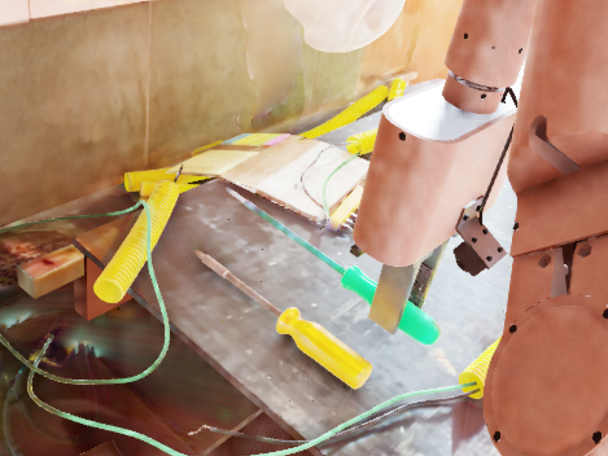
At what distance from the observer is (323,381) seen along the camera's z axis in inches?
20.56

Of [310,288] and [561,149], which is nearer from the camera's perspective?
[561,149]

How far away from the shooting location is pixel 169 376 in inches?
24.03

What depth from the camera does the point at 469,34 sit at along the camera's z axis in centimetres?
39.1

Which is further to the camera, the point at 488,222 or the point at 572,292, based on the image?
the point at 488,222

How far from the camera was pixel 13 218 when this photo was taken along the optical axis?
29.19 inches

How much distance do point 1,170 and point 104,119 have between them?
4.83 inches

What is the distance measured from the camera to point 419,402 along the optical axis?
1.697ft

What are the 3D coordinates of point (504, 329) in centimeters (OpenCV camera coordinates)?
(7.6, 3.9, 25.4)

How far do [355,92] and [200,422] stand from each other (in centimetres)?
71.7

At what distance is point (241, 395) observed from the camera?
23.85 inches

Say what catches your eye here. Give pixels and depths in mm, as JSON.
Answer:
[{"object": "green screwdriver", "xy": [350, 281], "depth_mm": 556}, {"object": "short yellow conduit", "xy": [126, 273], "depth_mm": 553}, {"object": "yellow handled screwdriver", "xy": [309, 330], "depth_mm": 530}, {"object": "flat rectangular slab", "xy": [279, 178], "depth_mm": 731}, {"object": "yellow bit holder", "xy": [349, 205], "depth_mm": 704}]

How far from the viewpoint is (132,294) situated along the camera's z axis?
57.1 cm

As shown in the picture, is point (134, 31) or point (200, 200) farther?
point (134, 31)

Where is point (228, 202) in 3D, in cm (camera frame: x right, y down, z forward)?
(-7.6, -2.6, 69.2)

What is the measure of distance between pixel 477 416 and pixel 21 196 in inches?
20.30

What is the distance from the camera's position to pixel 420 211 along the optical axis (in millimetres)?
407

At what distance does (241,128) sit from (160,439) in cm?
51.2
